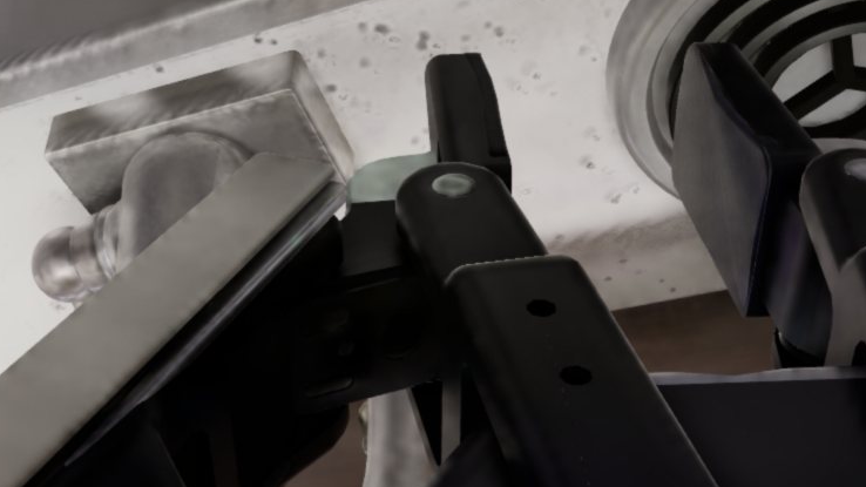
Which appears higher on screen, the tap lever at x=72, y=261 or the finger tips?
In the picture, the finger tips appear higher than the tap lever at x=72, y=261.

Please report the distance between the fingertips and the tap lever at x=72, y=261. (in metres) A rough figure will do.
Looks like 0.24 metres.

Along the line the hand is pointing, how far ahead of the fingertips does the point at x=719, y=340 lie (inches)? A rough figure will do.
About 8 inches along the axis.

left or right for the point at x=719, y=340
Should be right.

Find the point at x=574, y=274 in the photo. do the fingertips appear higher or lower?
In the photo, the fingertips appear higher than the point at x=574, y=274.

